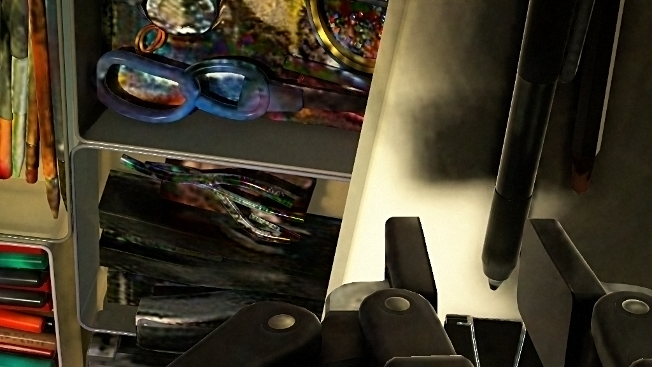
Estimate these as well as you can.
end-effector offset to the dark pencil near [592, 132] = right: 4.9 centimeters, up: 0.7 centimeters and forward: 7.3 centimeters
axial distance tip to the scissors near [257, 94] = 27.6 centimeters
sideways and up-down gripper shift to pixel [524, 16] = right: 2.5 centimeters and up: 4.2 centimeters
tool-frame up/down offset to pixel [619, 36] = up: 3.6 centimeters
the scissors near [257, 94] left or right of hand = left
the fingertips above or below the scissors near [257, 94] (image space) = below
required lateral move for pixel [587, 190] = right
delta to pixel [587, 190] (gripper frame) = right: 5.5 centimeters, down: 1.7 centimeters and forward: 8.8 centimeters
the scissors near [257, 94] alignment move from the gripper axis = left: 7.2 centimeters and down: 3.1 centimeters
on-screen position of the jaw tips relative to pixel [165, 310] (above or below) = above
